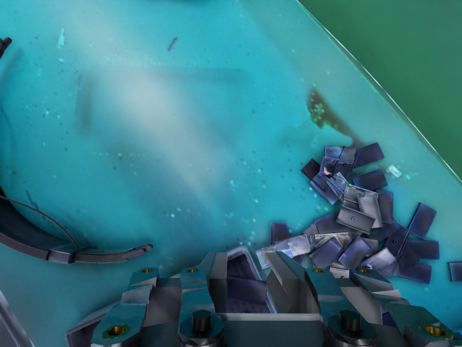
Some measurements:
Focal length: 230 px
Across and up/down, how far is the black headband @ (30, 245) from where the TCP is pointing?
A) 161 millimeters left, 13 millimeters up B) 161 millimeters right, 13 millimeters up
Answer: A
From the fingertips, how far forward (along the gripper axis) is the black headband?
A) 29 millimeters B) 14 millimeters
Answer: B
